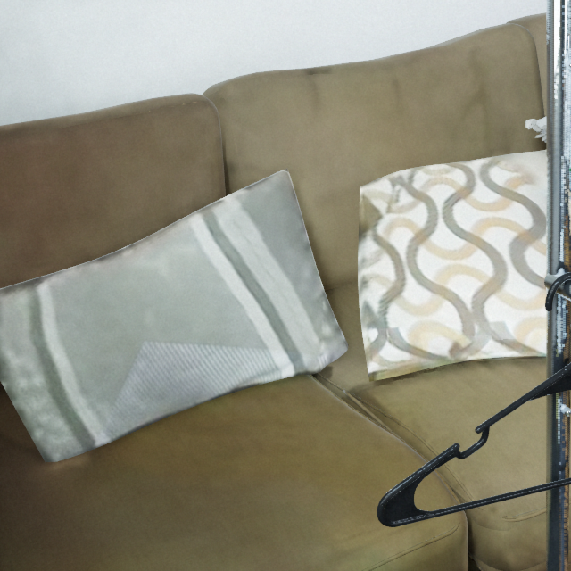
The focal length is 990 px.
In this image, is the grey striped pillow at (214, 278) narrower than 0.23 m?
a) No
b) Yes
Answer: a
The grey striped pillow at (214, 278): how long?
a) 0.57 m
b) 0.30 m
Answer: a
